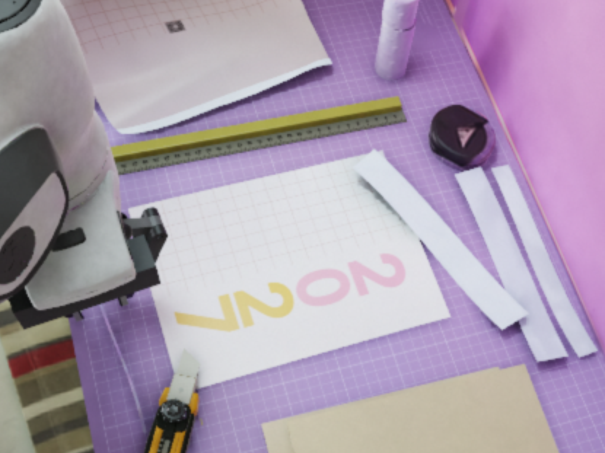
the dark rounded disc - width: 6.7 cm
